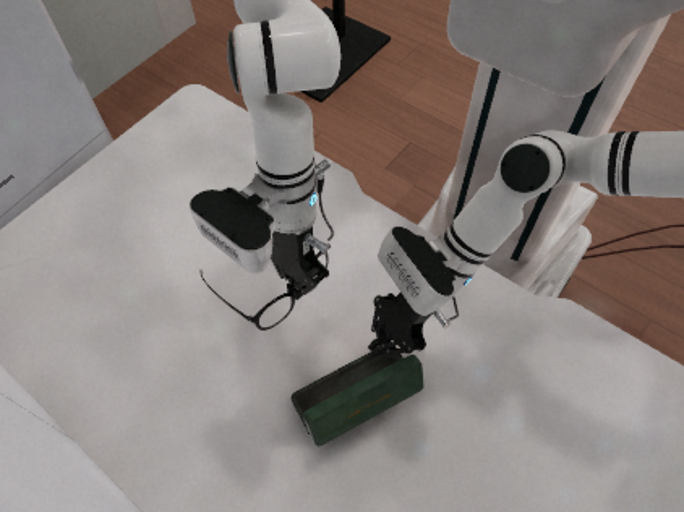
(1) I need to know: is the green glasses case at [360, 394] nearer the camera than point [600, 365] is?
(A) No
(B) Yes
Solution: B
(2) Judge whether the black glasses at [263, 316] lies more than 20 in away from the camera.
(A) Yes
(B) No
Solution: A
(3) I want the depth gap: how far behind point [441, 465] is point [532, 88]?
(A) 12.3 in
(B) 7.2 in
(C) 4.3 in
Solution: B
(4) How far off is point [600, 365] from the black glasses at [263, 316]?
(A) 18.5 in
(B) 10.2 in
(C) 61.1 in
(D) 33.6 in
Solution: A
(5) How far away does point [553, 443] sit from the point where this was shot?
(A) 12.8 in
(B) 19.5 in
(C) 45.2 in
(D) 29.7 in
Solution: D
